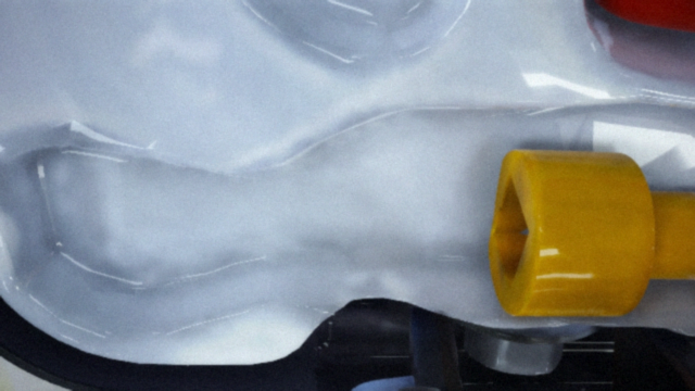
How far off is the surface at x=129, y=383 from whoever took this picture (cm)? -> 17.1 cm
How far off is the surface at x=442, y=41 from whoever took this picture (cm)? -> 12.6 cm
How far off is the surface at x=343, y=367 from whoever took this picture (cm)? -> 17.8 cm
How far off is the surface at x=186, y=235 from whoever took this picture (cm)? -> 15.8 cm
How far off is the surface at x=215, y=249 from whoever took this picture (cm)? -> 16.0 cm
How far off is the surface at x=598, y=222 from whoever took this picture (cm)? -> 12.9 cm
